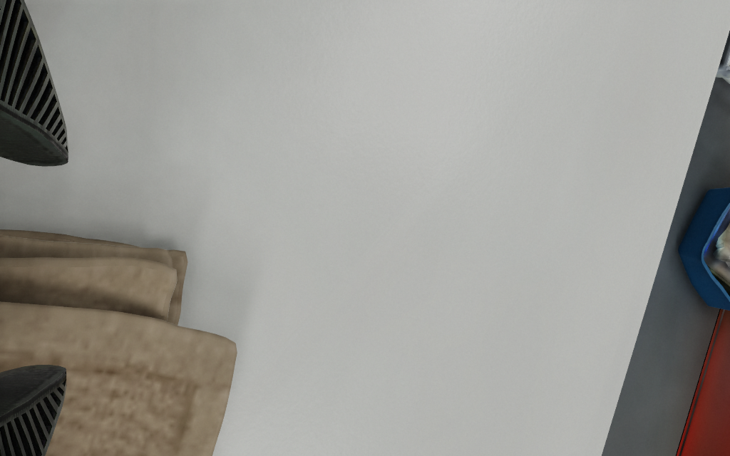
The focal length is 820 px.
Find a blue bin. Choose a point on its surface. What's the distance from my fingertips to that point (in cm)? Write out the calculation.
Where the fingertips would meet: pixel (55, 264), depth ~ 20.1 cm
Blue bin: pixel (708, 219), depth ~ 187.7 cm
Ahead = object depth - fingertip depth = 187.7 - 20.1 = 167.6 cm
Right of the fingertips ~ 86.2 cm
Down from the fingertips ~ -2.9 cm
Total distance = sqrt(ahead**2 + right**2 + down**2) = sqrt(167.6**2 + 86.2**2 + (-2.9)**2) = 188.5 cm
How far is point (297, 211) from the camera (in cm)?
34.2
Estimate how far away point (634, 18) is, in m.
0.452
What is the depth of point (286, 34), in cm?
32.8
